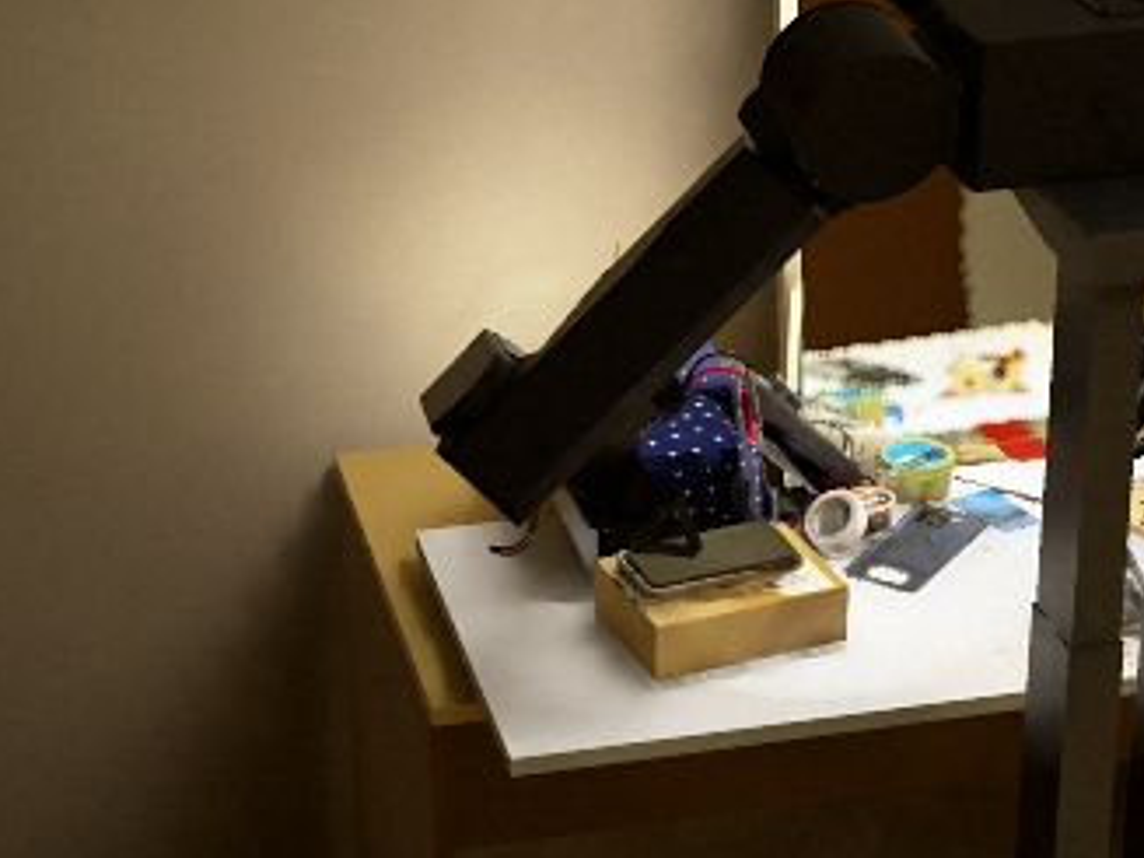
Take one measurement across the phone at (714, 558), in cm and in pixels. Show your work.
True span: about 15.5 cm
Edges: (626, 577), (790, 542)
Span in pixels = sqrt((790 - 626)^2 + (577 - 542)^2) = 168 px
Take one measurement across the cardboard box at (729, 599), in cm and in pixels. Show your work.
True span: about 21.7 cm
Edges: (605, 625), (841, 577)
Span in pixels = sqrt((841 - 605)^2 + (625 - 577)^2) = 241 px
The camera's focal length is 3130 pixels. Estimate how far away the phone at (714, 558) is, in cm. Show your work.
Depth = focal length * true span / span in pixels = 3130 * 15.5 / 168 = 288.8 cm
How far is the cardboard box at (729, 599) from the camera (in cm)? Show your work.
Depth = focal length * true span / span in pixels = 3130 * 21.7 / 241 = 281.8 cm
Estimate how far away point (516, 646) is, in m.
2.823
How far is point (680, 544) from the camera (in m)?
2.817
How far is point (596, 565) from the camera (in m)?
2.848
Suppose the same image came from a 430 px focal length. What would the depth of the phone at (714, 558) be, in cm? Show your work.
Depth = focal length * true span / span in pixels = 430 * 15.5 / 168 = 39.7 cm
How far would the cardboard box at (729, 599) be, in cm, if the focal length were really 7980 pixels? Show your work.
Depth = focal length * true span / span in pixels = 7980 * 21.7 / 241 = 718.5 cm
